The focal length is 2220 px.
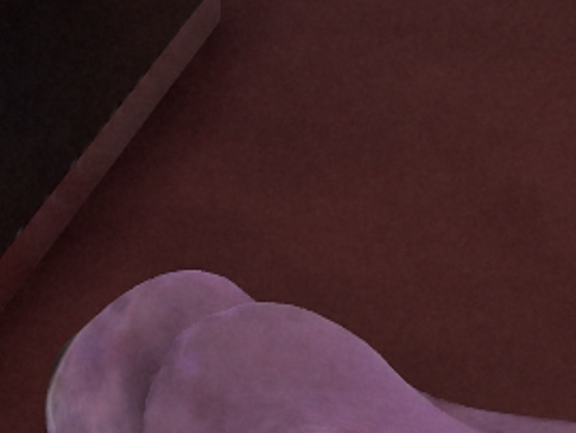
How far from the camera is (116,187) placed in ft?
1.485

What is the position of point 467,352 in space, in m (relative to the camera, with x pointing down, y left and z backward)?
(0.024, -0.032, -0.399)

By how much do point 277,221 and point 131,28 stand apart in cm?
5.7

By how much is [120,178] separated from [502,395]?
10.6 centimetres

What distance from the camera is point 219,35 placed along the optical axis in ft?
1.692

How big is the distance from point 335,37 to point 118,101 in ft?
0.304

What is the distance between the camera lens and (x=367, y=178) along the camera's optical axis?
1.494 ft

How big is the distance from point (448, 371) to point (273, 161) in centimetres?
8.4

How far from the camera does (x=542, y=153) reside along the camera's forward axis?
465 mm

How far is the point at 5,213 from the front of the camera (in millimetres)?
397

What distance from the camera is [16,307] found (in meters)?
0.412

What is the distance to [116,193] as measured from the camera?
1.477ft

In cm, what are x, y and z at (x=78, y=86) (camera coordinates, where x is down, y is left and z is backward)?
(-2.6, 4.2, -44.2)

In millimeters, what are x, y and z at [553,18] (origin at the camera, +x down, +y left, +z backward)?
(-47, -62, -523)

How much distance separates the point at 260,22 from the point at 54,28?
0.228ft

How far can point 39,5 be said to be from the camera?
479 millimetres

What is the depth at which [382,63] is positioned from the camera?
50.3 cm

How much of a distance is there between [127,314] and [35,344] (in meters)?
0.088
